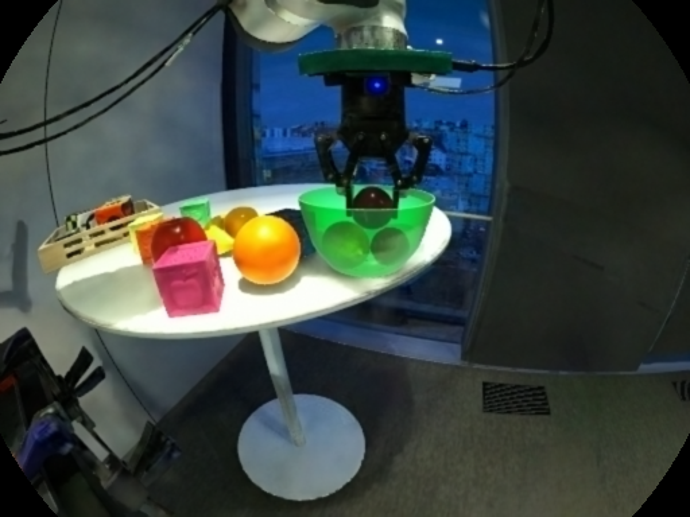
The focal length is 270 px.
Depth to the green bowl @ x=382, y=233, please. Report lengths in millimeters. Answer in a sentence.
The distance from the camera to the green bowl @ x=382, y=233 is 230mm.
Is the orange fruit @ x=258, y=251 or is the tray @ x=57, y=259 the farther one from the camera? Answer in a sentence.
Of the orange fruit @ x=258, y=251 and the tray @ x=57, y=259, the camera is farther from the tray.
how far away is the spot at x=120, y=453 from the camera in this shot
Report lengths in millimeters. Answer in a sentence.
The spot at x=120, y=453 appears at a camera distance of 729mm.
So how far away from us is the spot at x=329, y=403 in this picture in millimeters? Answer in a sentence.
The spot at x=329, y=403 lies at roughly 1245mm from the camera.
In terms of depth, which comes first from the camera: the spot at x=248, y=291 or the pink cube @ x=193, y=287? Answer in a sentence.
Comparing how far the spot at x=248, y=291 and the pink cube @ x=193, y=287 are from the camera, the nearer is the pink cube @ x=193, y=287.
